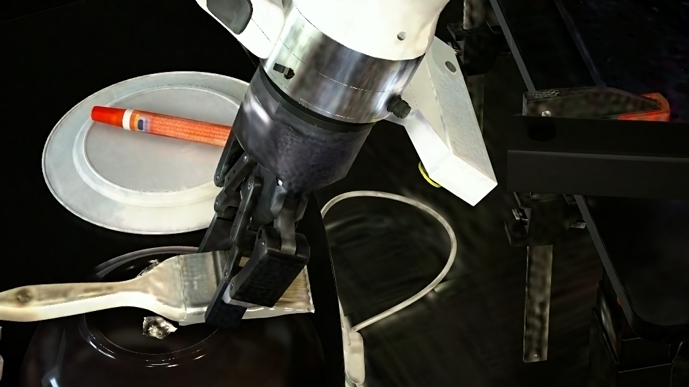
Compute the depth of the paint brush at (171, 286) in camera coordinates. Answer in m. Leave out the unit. 1.14
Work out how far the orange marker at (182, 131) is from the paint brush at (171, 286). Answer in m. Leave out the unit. 0.23
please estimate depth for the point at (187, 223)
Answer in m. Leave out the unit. 1.30
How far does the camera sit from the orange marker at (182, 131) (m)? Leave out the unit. 1.35
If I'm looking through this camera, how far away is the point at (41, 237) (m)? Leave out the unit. 1.30
